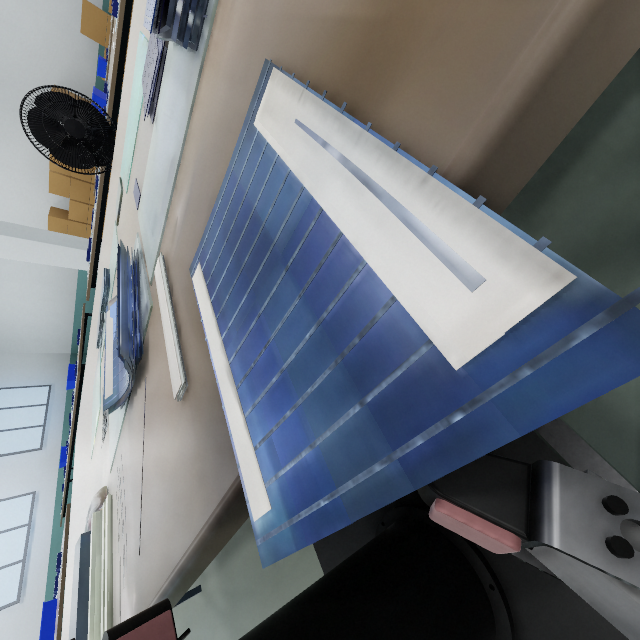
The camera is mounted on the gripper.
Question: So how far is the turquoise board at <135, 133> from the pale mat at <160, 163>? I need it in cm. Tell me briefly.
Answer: Straight line: 39.0 centimetres.

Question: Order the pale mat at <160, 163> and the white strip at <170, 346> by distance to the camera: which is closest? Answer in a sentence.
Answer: The white strip is nearer.

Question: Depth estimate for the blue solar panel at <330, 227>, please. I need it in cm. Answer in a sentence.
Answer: Its depth is about 10.5 centimetres.

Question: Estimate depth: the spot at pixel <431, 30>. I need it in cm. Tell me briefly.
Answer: 8.1 centimetres.

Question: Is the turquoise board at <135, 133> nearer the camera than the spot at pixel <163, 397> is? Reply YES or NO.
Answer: NO

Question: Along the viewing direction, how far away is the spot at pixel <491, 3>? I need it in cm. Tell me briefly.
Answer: About 6.8 centimetres from the camera.

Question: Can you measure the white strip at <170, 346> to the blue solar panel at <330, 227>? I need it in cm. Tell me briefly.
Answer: Estimated: 21.1 centimetres.

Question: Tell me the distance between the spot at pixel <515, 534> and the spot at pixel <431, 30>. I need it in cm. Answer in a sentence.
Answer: It's about 14.0 centimetres.

